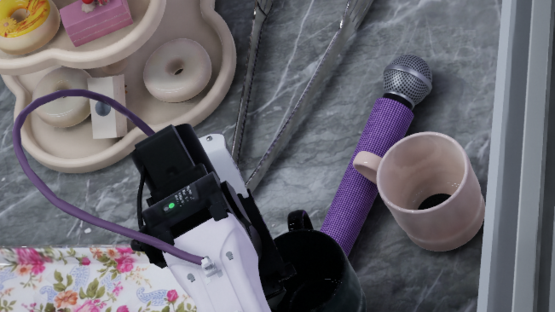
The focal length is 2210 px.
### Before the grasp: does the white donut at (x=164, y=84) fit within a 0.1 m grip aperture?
yes

